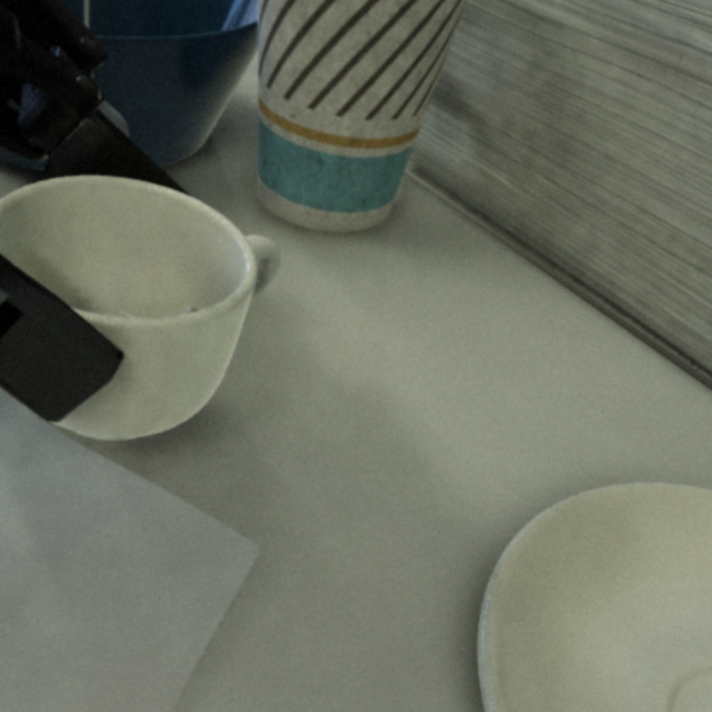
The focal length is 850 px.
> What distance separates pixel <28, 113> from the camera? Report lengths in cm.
21.5 cm
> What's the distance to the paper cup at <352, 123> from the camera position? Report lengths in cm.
30.6 cm
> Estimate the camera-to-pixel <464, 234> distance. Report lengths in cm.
35.7 cm
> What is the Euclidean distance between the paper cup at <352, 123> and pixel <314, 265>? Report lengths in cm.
5.4 cm
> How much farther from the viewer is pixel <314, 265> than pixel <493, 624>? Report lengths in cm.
14.0 cm
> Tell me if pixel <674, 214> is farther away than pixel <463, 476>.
yes
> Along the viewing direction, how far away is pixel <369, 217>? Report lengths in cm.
34.1 cm
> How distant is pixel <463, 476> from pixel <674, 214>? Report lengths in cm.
12.5 cm
